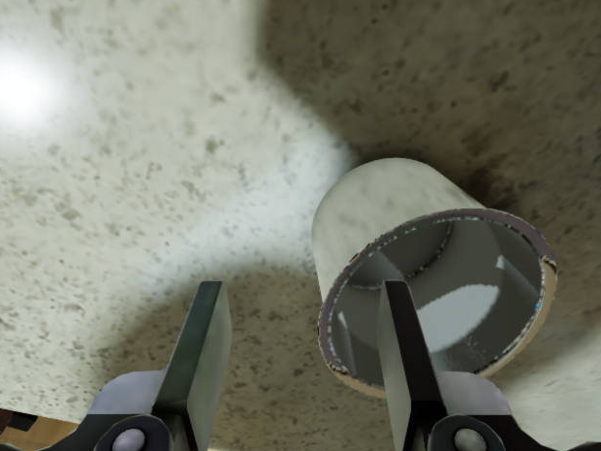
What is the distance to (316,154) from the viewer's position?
0.689ft

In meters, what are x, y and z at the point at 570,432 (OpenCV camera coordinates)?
(0.258, 0.197, 0.372)

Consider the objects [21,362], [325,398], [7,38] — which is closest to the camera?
[7,38]

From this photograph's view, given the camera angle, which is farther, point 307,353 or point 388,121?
point 307,353

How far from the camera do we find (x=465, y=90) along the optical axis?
8.00 inches

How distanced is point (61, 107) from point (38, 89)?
0.41 inches

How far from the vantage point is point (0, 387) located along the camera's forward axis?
0.851 ft

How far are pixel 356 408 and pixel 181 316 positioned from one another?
0.161 m

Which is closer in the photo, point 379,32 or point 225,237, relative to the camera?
point 379,32

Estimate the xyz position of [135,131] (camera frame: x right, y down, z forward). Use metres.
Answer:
(-0.078, -0.044, 0.194)

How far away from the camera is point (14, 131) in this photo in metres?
0.188

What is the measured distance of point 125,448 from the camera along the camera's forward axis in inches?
2.46

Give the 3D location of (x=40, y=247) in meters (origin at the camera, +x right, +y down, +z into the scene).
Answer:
(-0.137, 0.012, 0.217)

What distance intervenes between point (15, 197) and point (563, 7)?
278mm

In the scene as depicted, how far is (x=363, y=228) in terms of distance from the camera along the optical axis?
0.164m

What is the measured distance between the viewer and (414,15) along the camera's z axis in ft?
0.604

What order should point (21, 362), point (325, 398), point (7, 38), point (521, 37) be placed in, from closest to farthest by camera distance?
point (7, 38) < point (521, 37) < point (21, 362) < point (325, 398)

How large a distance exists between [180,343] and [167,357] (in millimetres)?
200

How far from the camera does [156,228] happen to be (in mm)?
219

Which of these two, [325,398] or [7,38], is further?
[325,398]

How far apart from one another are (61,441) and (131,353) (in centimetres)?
20.6

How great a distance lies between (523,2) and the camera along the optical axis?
0.612 ft

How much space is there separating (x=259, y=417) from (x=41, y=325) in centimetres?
16.3
